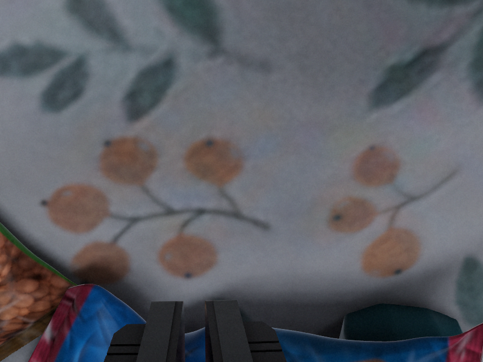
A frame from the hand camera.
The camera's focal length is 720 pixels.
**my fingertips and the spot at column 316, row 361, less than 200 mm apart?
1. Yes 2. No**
1

